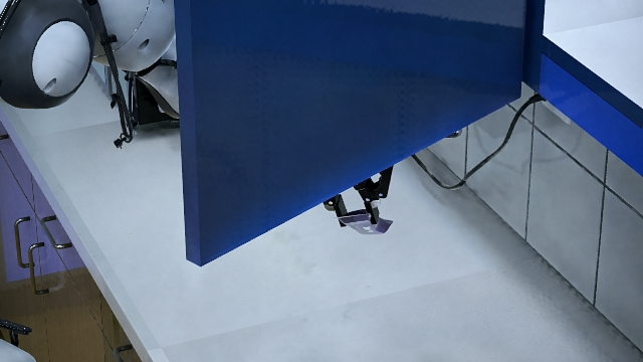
Work out how far the purple snack bar seen at column 364, row 225 is from the camera's viewpoint. I need it in metres. Round it.
=> 2.1 metres
Work out how far point column 99, row 150 is from the camera's viewpoint. I need it in metres. Round it.
=> 2.9 metres
Work out how far point column 358, row 69 is from the camera's viewpoint. I need it in metres. Round it.
=> 1.5 metres
Work out how far point column 516, row 204 is from the camera's viewpoint. I need it in metres. Round it.
=> 2.6 metres
Work out how far point column 538, row 41 is from the camera's viewpoint. I need it in metres. Round it.
=> 1.7 metres
Work out how far point column 142, row 1 is from the camera's viewpoint. I need it in metres. Round it.
=> 1.6 metres
What distance separates point column 110, row 220 from the camera, in metres? Round it.
=> 2.7 metres
